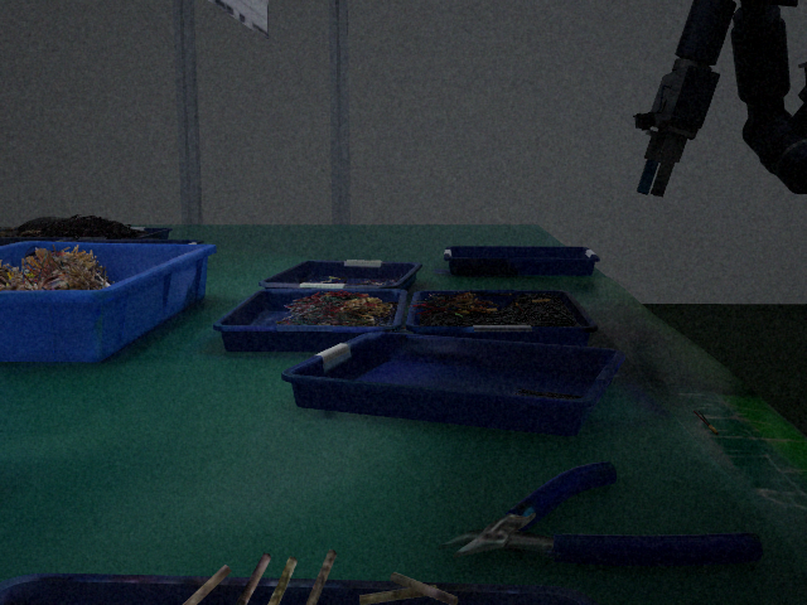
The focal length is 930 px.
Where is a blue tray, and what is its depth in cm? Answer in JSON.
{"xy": [478, 373], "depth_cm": 73.5}
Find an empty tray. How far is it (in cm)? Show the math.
Pixel: (552, 266)
Edge pixels: (444, 260), (600, 260)
Size in pixels = 600 - 444 = 156 px
True size ≈ 21.6 cm
Depth = focal length × true size / size in pixels = 930 × 21.6 / 156 = 128.8 cm
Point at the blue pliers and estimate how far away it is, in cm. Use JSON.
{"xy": [696, 552], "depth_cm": 39.9}
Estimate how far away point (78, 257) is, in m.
1.091
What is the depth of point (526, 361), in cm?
73.9
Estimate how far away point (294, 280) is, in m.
1.181
